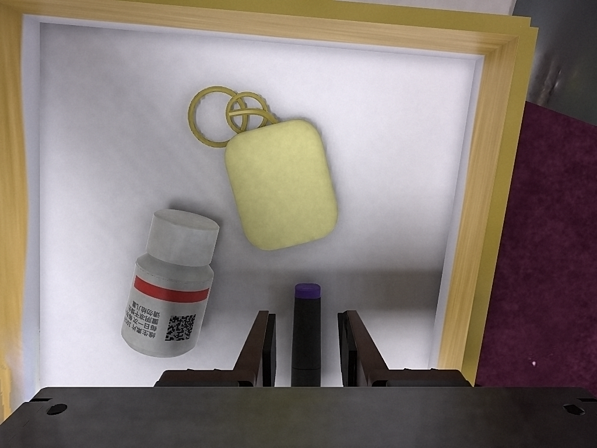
1. How big is the gap between the gripper tips and the yellow earbud case near (270, 200), in centimeters?
6.3
2. On which side, left or right, of the fingers is the white pill bottle near (172, 300)?
left
3. left or right for the point at (422, 122)
right
4. What's the left/right, up/down, in/out move that gets the jaws onto the point at (436, 70), in centimeters? Count right and up and forward as positive.
(6.2, 11.8, 4.3)
5. How far does the arm still need to advance before the fingertips are even with the white pill bottle near (172, 300), in centimeters?
0.6
6. Would the gripper have to move left or right to meet the point at (179, 300)?
left
